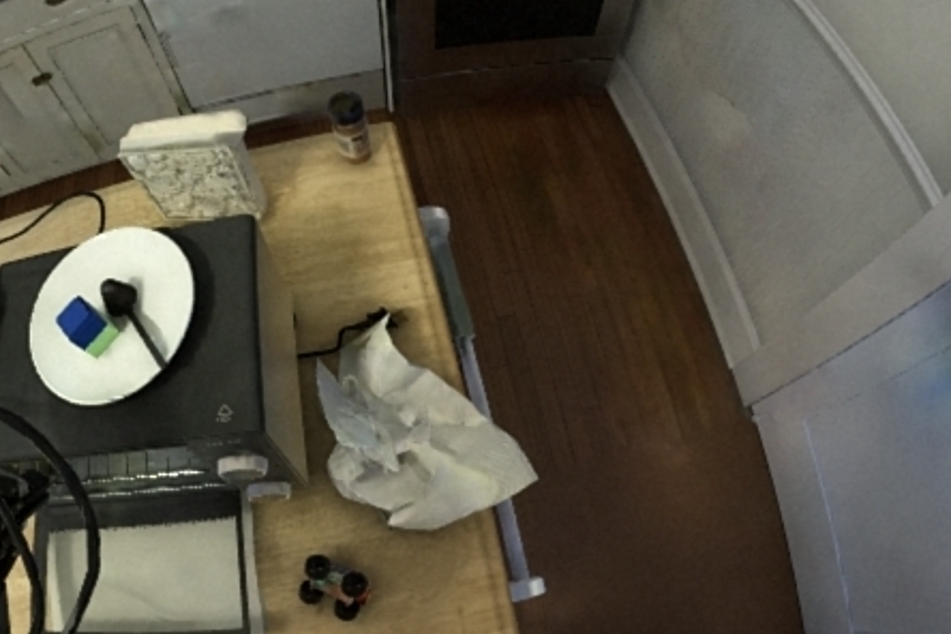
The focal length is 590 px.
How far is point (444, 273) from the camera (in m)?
0.827
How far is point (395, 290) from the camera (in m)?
0.724
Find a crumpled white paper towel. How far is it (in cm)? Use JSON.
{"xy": [433, 431], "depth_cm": 61.5}
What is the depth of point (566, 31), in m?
1.600
